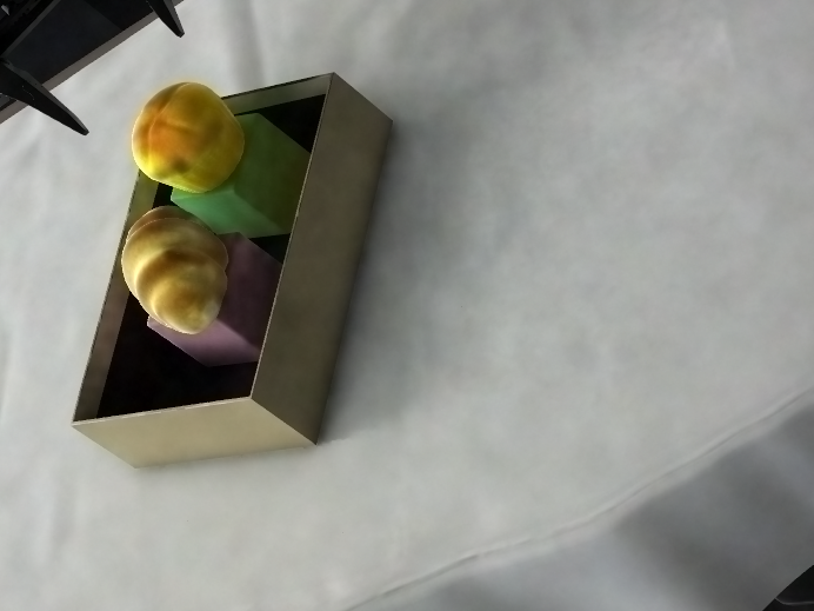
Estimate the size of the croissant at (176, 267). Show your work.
True span ≈ 8.0 cm
Opposite edges: (133, 224), (219, 310)
Span in pixels = √((219 − 133)² + (310 − 224)²) = 122 px
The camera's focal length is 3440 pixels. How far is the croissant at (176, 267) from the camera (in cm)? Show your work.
Distance = focal length × true span ÷ span in pixels = 3440 × 8.0 ÷ 122 = 225.6 cm
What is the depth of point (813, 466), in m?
1.96
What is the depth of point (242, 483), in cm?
219.3
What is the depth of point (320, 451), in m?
2.16
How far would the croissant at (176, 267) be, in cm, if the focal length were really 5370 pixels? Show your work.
Distance = focal length × true span ÷ span in pixels = 5370 × 8.0 ÷ 122 = 352.1 cm
